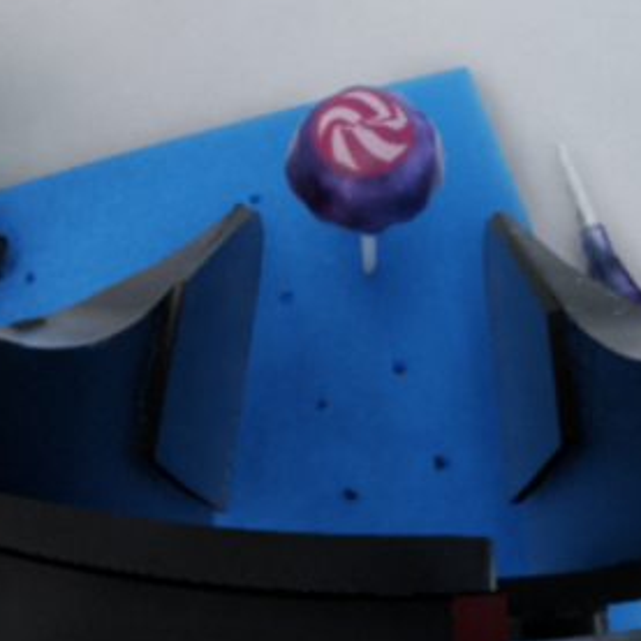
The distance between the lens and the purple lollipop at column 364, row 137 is 10 cm.
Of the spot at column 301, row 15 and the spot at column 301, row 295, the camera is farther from the spot at column 301, row 15.
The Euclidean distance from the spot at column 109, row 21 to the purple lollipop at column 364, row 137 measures 16 cm.
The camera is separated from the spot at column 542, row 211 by 18 cm.
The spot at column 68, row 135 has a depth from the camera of 20 cm.
